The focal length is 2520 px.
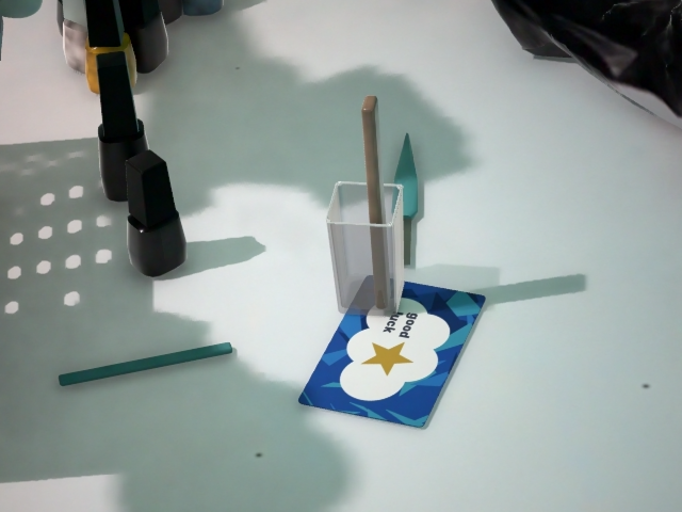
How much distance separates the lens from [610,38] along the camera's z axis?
1.47m

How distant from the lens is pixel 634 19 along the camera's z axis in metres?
1.47

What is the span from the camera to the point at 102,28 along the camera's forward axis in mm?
1488

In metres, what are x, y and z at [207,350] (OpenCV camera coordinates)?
(-0.070, 0.049, 1.320)

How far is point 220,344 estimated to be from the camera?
1.32 m

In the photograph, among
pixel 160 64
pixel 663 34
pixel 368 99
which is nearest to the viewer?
pixel 368 99

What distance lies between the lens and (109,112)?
4.574 feet

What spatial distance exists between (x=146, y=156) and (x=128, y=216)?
0.04m

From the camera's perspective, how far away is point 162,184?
134.6cm

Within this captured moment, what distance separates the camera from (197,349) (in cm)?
132.1

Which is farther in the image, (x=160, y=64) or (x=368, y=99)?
(x=160, y=64)

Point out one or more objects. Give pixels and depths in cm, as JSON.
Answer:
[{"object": "clear cup", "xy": [358, 261], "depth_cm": 131.3}, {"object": "brown stick", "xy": [375, 163], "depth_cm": 127.4}, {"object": "blue card", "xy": [382, 368], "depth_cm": 130.3}]

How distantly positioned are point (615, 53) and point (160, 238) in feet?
0.98

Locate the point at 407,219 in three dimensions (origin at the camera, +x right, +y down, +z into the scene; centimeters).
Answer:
(3.7, -2.0, 139.8)

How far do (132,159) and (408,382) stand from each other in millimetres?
193

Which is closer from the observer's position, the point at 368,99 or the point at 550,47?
the point at 368,99

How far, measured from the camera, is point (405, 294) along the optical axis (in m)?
1.35

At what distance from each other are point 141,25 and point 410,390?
342mm
